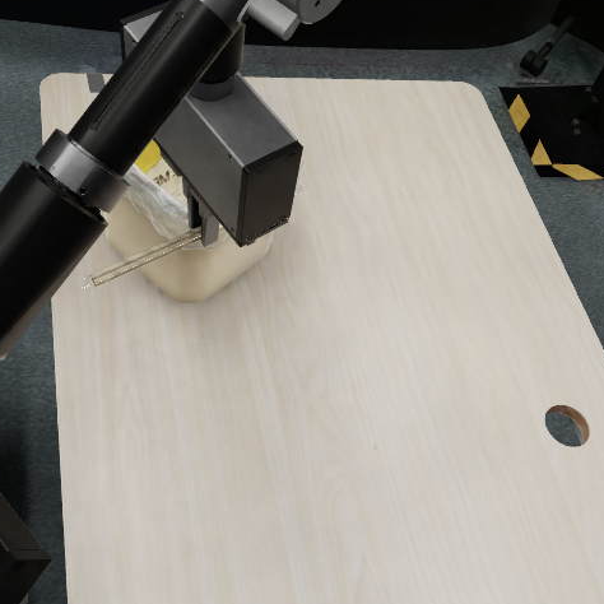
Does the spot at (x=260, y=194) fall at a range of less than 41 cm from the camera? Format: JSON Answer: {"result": false}
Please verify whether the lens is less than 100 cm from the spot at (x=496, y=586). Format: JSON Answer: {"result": true}
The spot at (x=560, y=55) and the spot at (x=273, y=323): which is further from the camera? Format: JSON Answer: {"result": "spot at (x=560, y=55)"}
